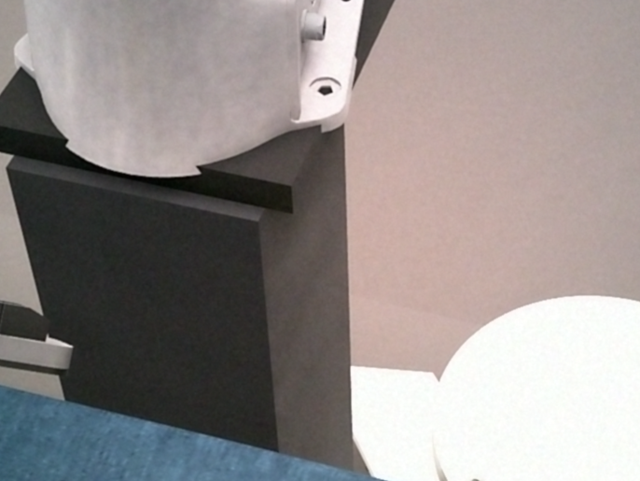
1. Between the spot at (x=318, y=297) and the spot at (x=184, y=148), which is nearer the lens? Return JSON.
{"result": "spot at (x=184, y=148)"}
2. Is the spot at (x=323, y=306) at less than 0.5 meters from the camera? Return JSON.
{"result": false}
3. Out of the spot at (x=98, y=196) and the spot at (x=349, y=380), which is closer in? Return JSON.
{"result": "spot at (x=98, y=196)"}
